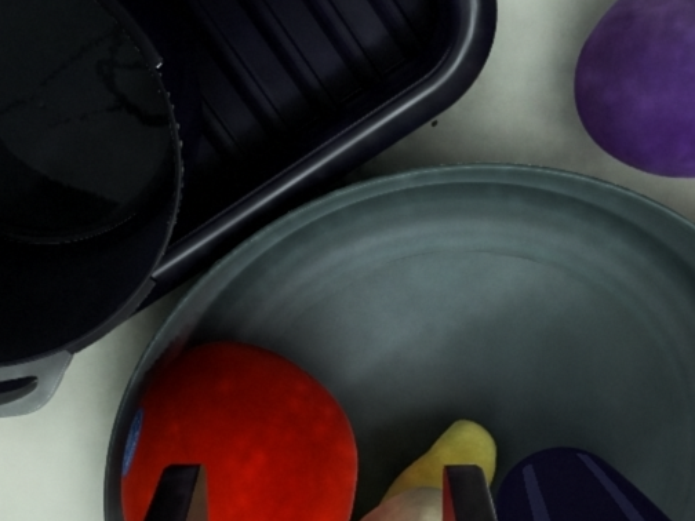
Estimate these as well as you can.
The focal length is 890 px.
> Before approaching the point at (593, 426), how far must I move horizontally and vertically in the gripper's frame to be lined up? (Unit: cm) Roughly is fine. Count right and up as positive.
[10, -8]
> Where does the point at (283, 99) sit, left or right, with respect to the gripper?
left
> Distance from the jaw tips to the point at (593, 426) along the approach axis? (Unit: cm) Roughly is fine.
17
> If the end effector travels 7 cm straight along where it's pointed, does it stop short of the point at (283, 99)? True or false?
True
